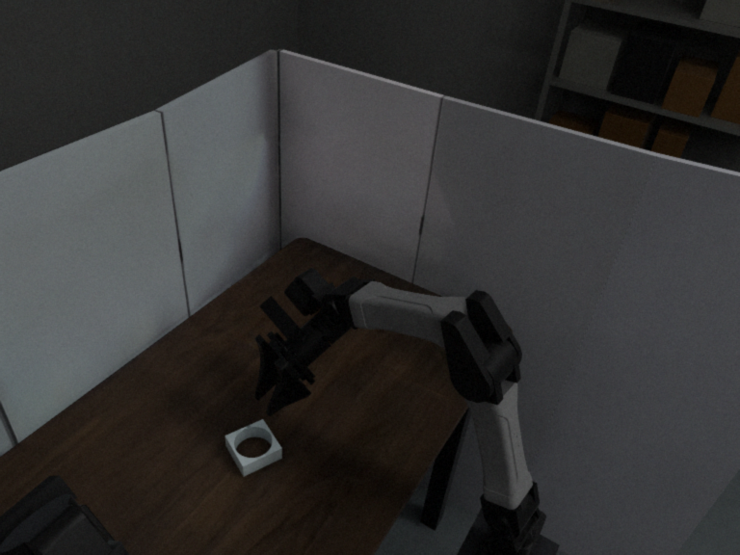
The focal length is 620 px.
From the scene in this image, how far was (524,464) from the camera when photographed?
3.006 feet

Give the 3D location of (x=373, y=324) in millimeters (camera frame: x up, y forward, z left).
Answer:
(-71, 930, -5)

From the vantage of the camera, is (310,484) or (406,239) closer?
(310,484)

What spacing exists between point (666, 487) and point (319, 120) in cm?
117.7

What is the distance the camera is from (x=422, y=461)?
1070mm

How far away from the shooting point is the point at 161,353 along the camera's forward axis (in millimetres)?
1220

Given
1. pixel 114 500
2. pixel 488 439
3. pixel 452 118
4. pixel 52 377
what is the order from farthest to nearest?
pixel 452 118 → pixel 52 377 → pixel 114 500 → pixel 488 439

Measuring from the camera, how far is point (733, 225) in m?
1.070

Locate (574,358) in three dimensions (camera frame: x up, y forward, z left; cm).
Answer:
(-18.0, 136.0, -45.3)

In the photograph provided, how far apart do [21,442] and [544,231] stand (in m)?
1.026

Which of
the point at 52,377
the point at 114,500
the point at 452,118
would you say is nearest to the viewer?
the point at 114,500

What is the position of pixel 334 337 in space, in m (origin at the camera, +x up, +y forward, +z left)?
(-0.100, 1.022, 0.058)

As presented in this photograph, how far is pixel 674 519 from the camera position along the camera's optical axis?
4.941 feet

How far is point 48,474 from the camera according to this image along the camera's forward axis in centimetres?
99.1

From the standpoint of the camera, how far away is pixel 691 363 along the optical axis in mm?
1252

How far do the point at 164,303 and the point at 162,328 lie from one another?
0.194ft

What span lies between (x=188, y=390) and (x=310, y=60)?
71.8 cm

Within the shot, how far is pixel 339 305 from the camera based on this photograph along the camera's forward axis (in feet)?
3.136

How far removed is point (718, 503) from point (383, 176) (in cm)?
151.1

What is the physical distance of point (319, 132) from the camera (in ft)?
4.535

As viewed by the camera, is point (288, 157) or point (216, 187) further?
point (288, 157)

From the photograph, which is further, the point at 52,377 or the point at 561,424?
the point at 561,424

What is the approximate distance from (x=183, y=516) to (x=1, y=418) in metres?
0.339
